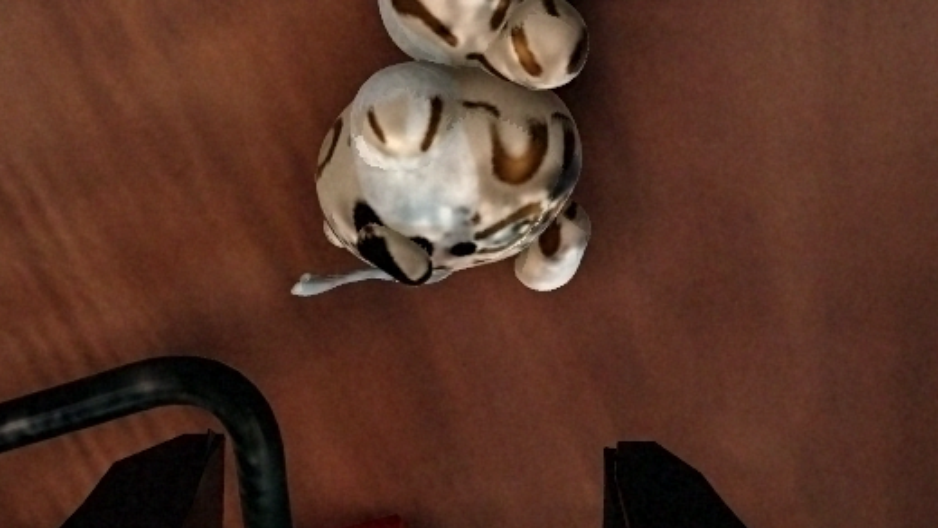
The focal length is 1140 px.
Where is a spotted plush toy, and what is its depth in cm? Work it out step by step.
Position in the image: (452, 125)
Edges: (322, 147), (581, 147)
Size in pixels = 581 - 322 = 259 px
True size ~ 4.2 cm
Depth = focal length * true size / size in pixels = 1140 * 4.2 / 259 = 18.5 cm
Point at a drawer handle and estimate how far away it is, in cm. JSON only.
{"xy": [129, 395], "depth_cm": 18.5}
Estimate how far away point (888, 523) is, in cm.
24.2
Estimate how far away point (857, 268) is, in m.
0.215
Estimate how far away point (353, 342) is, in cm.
22.2
